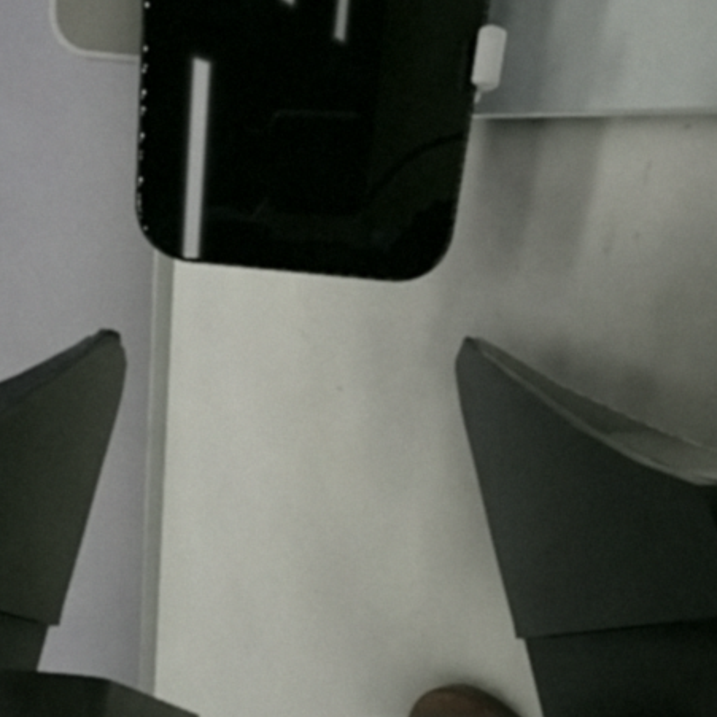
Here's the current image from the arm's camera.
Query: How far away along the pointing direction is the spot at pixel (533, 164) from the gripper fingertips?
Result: About 5.4 cm
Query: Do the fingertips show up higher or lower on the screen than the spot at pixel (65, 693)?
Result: Higher
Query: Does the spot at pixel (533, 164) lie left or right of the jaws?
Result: Right
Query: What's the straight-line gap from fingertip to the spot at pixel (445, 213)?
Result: About 4.6 cm
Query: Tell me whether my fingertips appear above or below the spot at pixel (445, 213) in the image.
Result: Below
